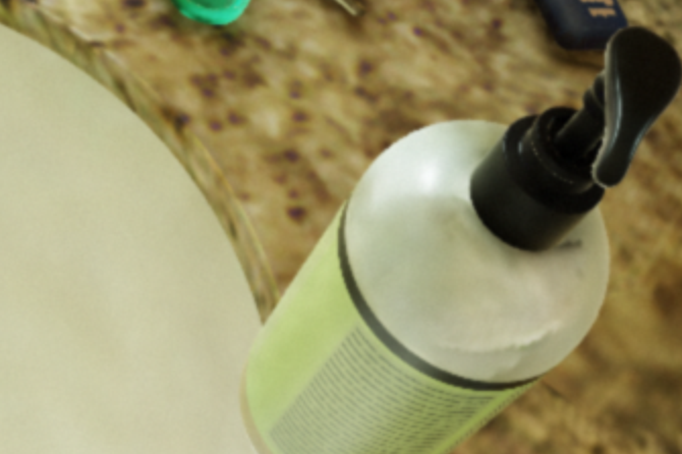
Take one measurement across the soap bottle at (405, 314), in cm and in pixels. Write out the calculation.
Actual size ≈ 6.2 cm
Edge pixels: (319, 238), (507, 405)
Apparent size = √((507 − 319)² + (405 − 238)²) = 251 px
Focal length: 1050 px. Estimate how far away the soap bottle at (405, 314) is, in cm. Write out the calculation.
Distance = focal length × actual size ÷ apparent size = 1050 × 6.2 ÷ 251 = 25.9 cm
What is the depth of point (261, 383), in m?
0.296
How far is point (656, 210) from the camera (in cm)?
44.8
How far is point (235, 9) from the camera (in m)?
0.395
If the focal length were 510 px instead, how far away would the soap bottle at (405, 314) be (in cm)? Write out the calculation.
Distance = focal length × actual size ÷ apparent size = 510 × 6.2 ÷ 251 = 12.6 cm
